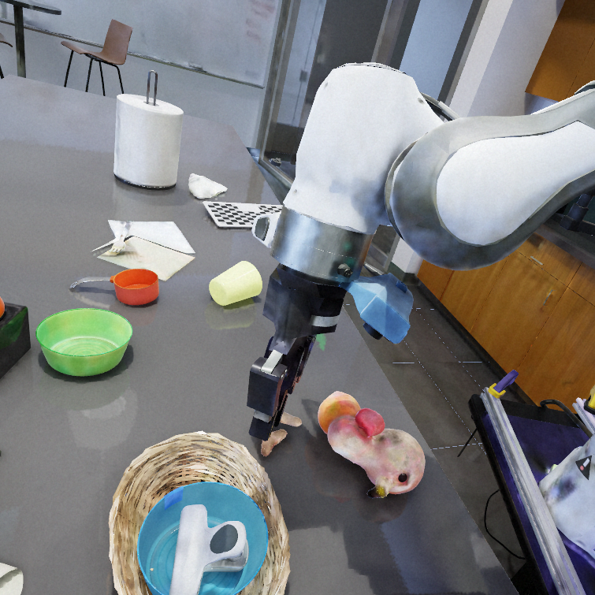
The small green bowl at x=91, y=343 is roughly 120 millimeters across.
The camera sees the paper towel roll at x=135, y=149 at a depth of 1197 millimeters.
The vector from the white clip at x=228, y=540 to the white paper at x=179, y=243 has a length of 769 millimeters.
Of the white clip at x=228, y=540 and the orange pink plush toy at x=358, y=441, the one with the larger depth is the orange pink plush toy.
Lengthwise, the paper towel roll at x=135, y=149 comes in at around 255 millimeters.
